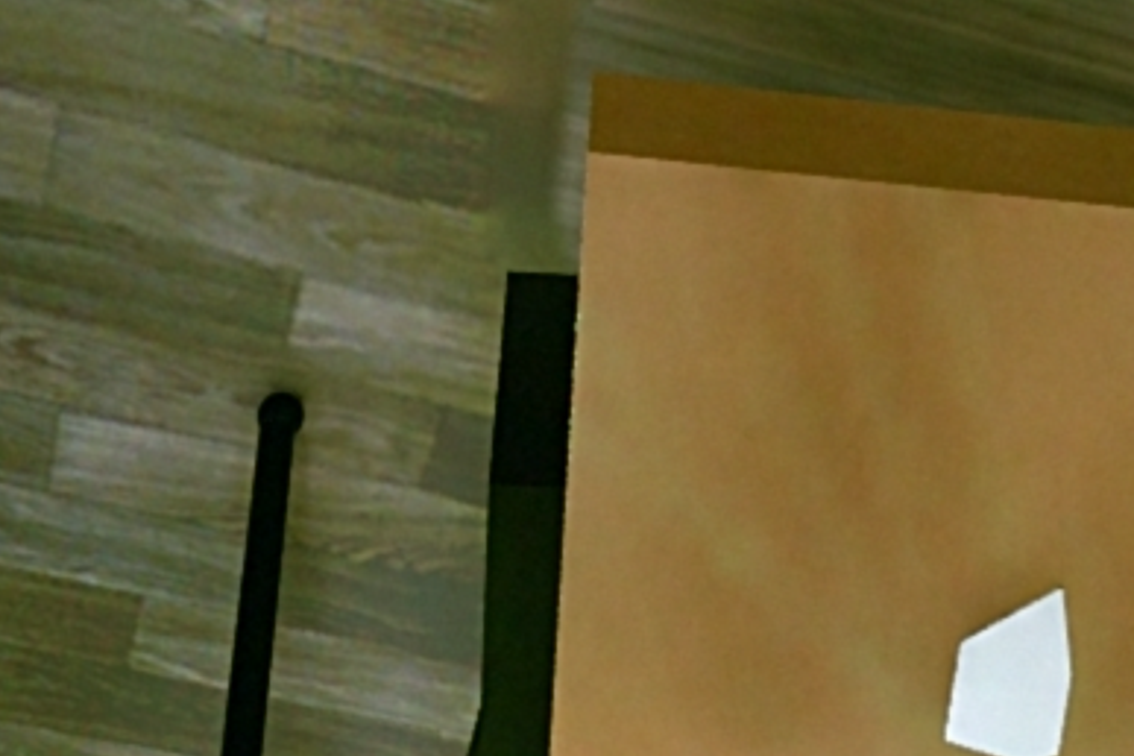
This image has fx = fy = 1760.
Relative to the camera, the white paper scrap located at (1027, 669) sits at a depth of 185 millimetres.
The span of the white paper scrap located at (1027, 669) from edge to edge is 12 millimetres.
